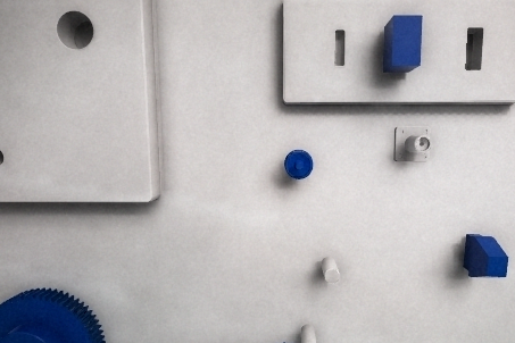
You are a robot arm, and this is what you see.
Input: Please tell me how long the blue rectangular peg @ (407, 44) is. Reply in plain English.
Output: Probably 2.4 centimetres.
Input: How wide is the blue rectangular peg @ (407, 44) where the fingers would close on it? Reply in plain English.
Output: 1.7 centimetres
Input: Grasp planning: width of the small blue peg @ (298, 160)? Reply in plain English.
Output: 1.4 centimetres or so.
